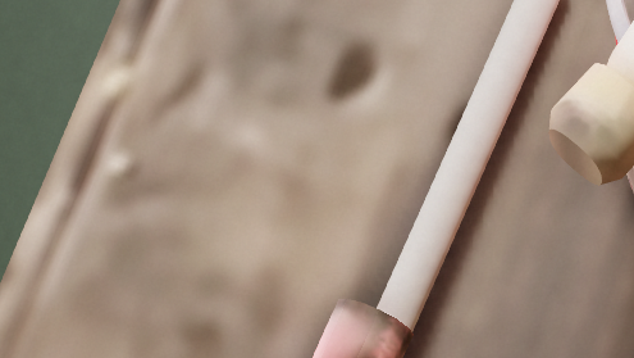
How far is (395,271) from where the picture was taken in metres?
0.569

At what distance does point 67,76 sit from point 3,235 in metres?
0.050

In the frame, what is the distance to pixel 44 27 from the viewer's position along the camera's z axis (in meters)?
1.010

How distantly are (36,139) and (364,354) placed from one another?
45.0 cm

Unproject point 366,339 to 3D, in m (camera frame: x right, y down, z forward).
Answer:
(0.008, 0.025, 0.558)

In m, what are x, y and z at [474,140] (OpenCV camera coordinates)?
(0.025, -0.006, 0.575)

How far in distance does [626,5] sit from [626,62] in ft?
0.066

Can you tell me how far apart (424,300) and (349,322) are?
0.050 ft

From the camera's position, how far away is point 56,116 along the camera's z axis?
1000 mm

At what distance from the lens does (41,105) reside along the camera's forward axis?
1.001 m

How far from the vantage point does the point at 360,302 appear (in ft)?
1.839

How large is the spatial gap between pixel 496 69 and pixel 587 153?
0.080 meters

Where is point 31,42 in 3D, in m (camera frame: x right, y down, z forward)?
(-0.081, -0.038, 1.009)

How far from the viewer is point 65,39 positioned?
1008mm

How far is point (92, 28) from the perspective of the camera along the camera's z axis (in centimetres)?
100.8

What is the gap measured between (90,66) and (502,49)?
43.3 centimetres

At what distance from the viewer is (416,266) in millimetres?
568

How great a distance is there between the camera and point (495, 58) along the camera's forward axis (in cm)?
58.2
